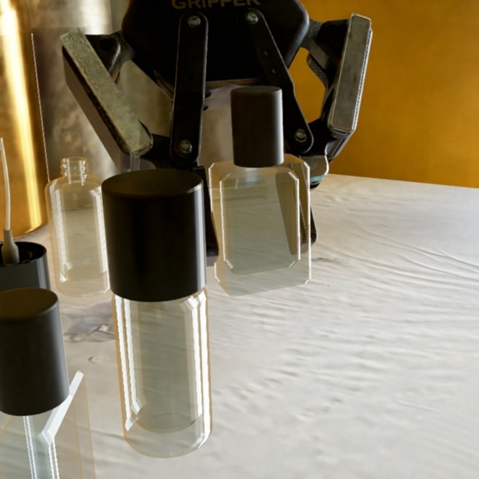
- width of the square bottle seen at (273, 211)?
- 37 mm
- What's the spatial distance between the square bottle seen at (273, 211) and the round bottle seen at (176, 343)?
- 71 mm
